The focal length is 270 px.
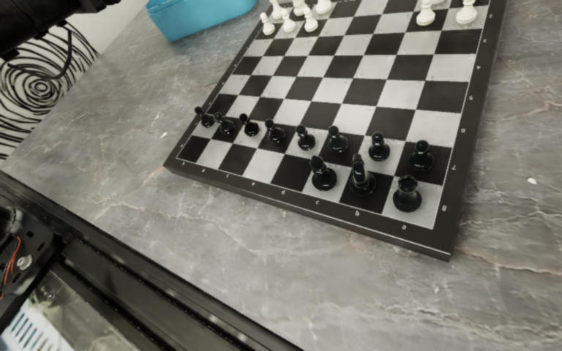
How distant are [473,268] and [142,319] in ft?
0.863

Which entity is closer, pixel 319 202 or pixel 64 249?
pixel 319 202

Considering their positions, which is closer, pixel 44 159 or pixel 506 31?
pixel 506 31

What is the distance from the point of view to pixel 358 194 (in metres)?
0.201

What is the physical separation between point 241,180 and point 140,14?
2.020 ft

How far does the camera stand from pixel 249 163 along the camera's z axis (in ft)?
0.849

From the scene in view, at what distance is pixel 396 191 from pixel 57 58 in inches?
29.58

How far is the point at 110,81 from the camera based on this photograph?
51.2 centimetres

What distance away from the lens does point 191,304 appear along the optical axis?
23.3cm

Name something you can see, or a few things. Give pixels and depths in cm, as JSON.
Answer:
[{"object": "black chess rook", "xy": [408, 183], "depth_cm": 16.9}, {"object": "black chess pawn", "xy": [279, 137], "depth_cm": 25.3}, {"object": "black chess knight", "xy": [358, 183], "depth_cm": 18.7}]

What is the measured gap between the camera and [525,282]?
159 mm

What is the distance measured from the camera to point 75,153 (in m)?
0.424

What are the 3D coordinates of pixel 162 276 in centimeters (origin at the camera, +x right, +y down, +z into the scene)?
(-10.7, 9.1, 24.7)

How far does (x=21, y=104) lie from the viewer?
22.23 inches

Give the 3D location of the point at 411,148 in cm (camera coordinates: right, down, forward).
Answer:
(9.9, -2.0, 20.6)

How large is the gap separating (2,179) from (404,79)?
0.626 metres

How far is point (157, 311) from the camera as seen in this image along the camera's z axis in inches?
9.11

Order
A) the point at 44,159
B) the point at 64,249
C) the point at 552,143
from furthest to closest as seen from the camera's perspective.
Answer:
the point at 44,159, the point at 64,249, the point at 552,143
